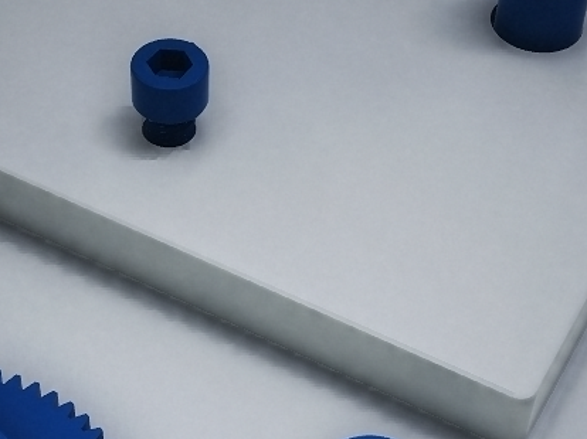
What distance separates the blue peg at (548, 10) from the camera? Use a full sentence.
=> The distance between the lens and the blue peg at (548, 10) is 272 millimeters.
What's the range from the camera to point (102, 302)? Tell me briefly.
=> The picture puts point (102, 302) at a depth of 251 millimeters.
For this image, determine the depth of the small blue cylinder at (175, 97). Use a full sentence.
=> From where the picture was taken, the small blue cylinder at (175, 97) is about 247 millimeters away.
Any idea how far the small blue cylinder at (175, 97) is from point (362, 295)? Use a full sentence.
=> Measured point to point, the small blue cylinder at (175, 97) and point (362, 295) are 44 millimeters apart.
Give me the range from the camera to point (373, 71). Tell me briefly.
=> From the lens, point (373, 71) is about 273 millimeters away.
